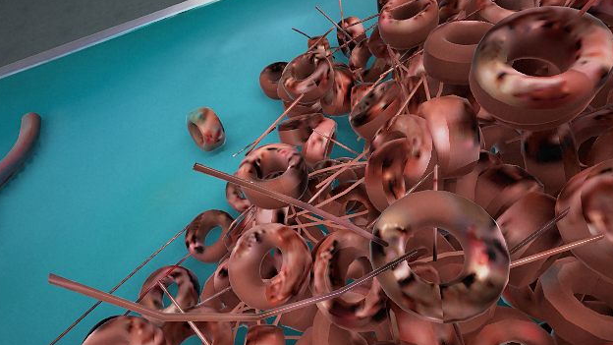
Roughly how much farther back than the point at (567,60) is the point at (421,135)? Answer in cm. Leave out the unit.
2.2
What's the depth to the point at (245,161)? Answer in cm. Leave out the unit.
11.5
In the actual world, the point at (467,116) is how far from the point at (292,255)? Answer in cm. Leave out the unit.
6.5
